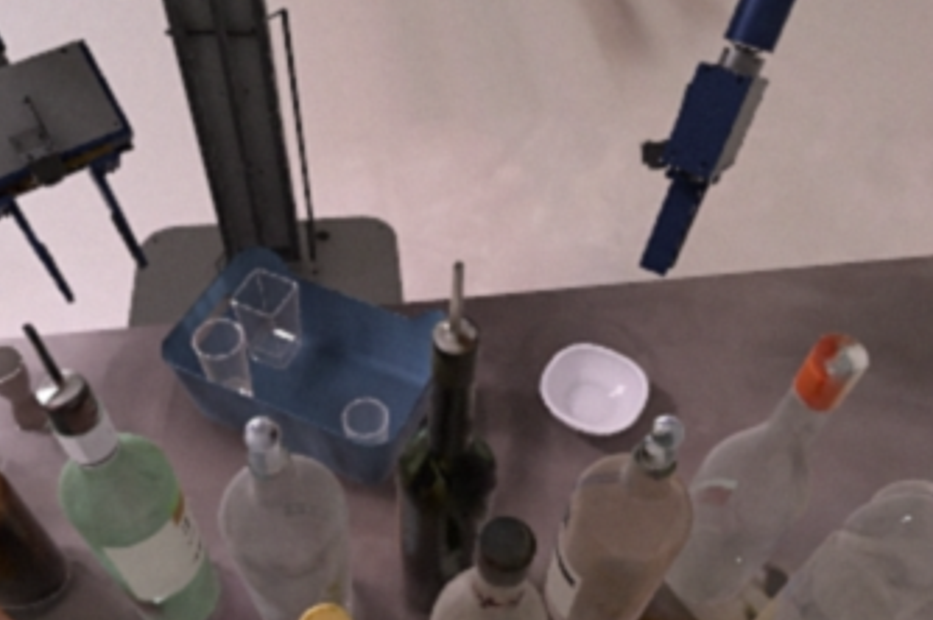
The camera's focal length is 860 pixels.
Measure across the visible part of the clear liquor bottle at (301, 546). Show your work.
Physical span ≈ 8.6 cm
Endpoints: (240, 577), (348, 523)
Span in the image = sqrt((348 - 240)^2 + (577 - 523)^2) = 121 px
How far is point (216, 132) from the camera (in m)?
1.415
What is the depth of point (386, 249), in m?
1.720
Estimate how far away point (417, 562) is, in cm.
65.1
